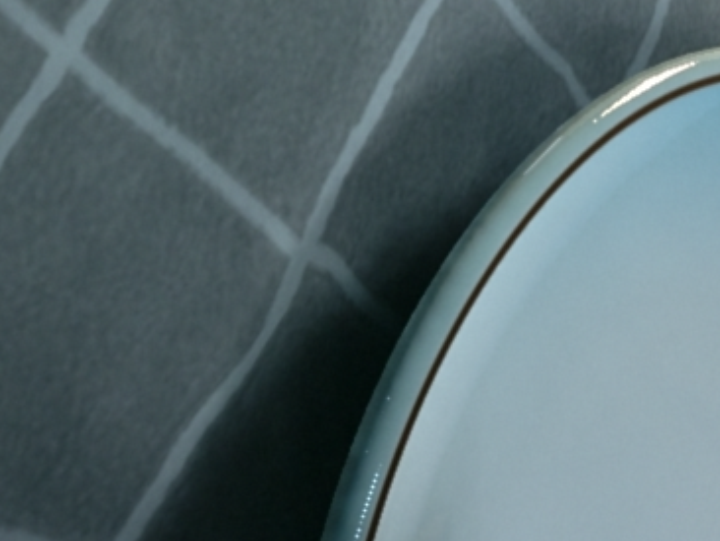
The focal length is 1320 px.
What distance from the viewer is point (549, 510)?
7.36 inches

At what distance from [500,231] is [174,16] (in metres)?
0.04

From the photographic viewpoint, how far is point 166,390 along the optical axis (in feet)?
0.50

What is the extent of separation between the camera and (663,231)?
0.20 m

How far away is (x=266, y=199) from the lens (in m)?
0.16

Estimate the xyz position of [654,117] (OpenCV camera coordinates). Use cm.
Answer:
(4.0, -2.1, 17.6)

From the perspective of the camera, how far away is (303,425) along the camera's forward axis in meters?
0.17

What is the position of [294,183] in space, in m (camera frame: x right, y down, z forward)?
(-0.008, -0.011, 0.162)

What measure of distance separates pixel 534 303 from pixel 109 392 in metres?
0.06

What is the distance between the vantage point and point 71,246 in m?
0.14

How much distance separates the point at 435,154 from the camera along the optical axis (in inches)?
6.98

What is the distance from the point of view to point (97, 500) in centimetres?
14.8

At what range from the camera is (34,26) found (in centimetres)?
13.7

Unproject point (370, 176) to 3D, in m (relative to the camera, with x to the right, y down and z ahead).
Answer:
(0.001, -0.012, 0.170)
